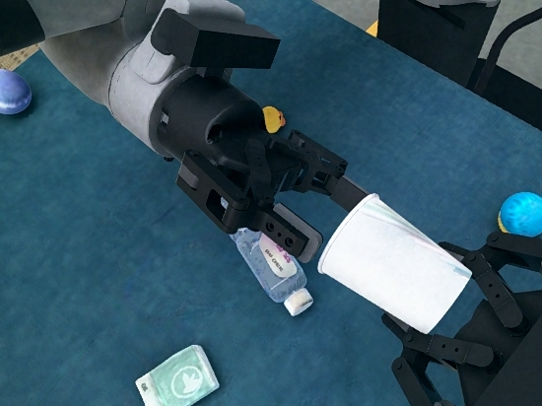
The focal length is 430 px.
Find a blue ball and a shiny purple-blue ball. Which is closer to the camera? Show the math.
Blue ball: pixel (525, 220), depth ≈ 45.8 cm
Shiny purple-blue ball: pixel (5, 91), depth ≈ 58.5 cm
Comparison: 45.8 < 58.5
Closer to the camera: blue ball
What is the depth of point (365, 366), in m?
0.468
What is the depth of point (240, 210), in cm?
25.5
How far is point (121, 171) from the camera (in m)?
0.582
